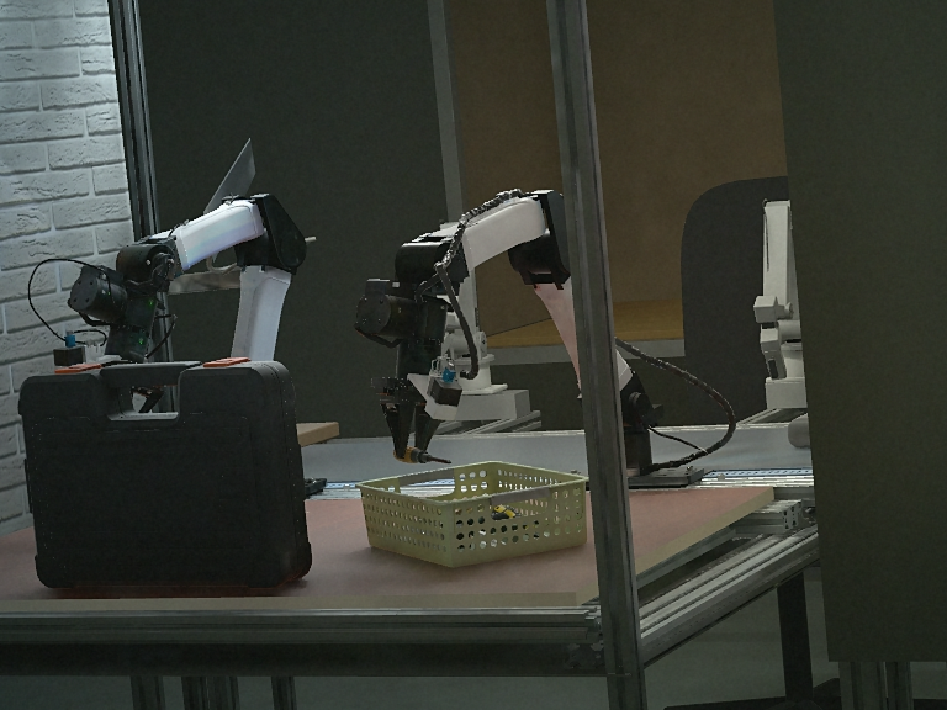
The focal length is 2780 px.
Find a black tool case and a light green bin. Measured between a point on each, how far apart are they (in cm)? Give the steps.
Black tool case: pixel (204, 502), depth: about 340.5 cm
Light green bin: pixel (556, 530), depth: about 358.2 cm
Gap in the image plane: about 43.0 cm
Depth gap = 358.2 - 340.5 = 17.7 cm
Distance = sqrt(gap in the image plane^2 + depth gap^2) = sqrt(43.0^2 + 17.7^2) = 46.5 cm
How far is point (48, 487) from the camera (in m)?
3.504
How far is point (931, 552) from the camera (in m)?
2.969
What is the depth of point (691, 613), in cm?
331.0
